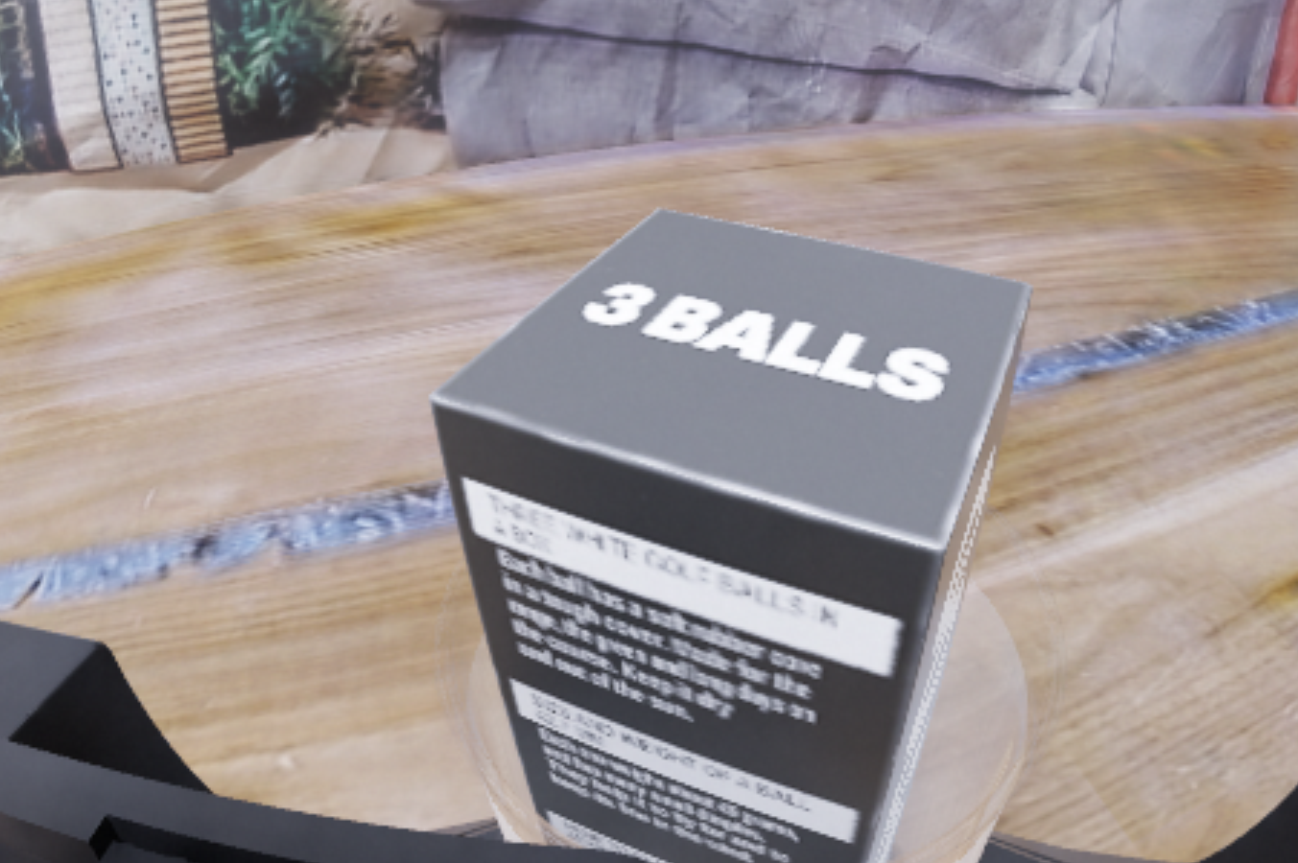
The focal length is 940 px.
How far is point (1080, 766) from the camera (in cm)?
18.7
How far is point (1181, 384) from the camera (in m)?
0.32
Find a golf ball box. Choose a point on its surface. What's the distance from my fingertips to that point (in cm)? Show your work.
Where the fingertips would meet: at (739, 847), depth ≈ 14.5 cm
Golf ball box: at (804, 453), depth ≈ 6.9 cm
Ahead = object depth − fingertip depth = 6.9 − 14.5 = -7.6 cm
Right of the fingertips ≈ 0.5 cm
Down from the fingertips ≈ -7.5 cm
Distance = √(ahead² + right² + down²) = √((-7.6)² + 0.5² + (-7.5)²) = 10.7 cm
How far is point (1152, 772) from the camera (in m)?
0.18
